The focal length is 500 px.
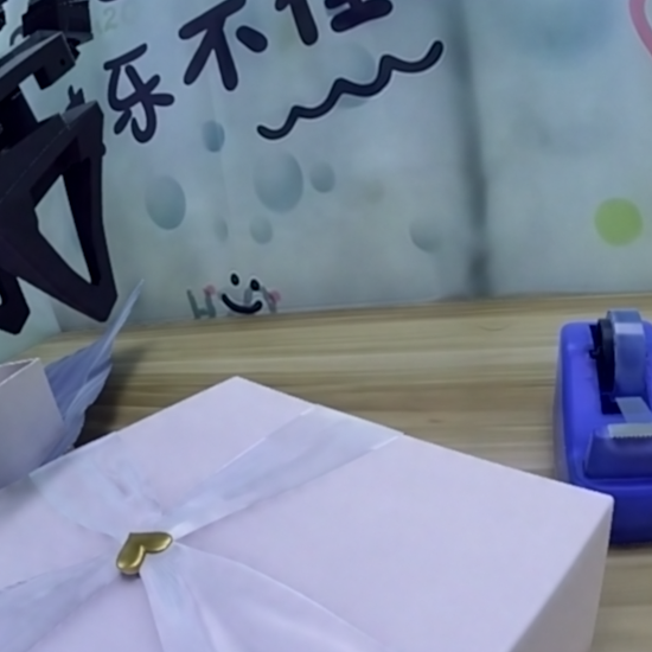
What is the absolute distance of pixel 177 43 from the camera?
1.600 feet

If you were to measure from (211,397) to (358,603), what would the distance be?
12.1 centimetres

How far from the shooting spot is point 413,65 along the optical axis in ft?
1.34

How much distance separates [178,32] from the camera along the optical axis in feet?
1.58

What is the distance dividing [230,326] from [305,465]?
430mm

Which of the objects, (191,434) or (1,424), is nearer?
(191,434)

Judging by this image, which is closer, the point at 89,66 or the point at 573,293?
the point at 573,293

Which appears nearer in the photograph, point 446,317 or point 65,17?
point 65,17

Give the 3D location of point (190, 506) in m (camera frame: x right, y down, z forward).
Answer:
(-0.035, 0.044, 0.117)

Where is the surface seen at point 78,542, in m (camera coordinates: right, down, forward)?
(-0.067, 0.054, 0.113)

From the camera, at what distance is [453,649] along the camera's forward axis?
67mm

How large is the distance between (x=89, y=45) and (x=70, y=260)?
300 mm

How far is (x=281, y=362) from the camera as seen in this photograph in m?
0.41

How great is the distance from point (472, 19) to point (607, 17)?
12.7 cm

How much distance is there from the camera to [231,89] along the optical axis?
485mm

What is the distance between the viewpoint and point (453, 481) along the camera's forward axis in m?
0.11

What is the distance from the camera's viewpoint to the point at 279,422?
6.27 inches

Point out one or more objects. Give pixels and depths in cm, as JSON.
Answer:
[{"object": "tape roll", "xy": [618, 378], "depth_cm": 17.7}]
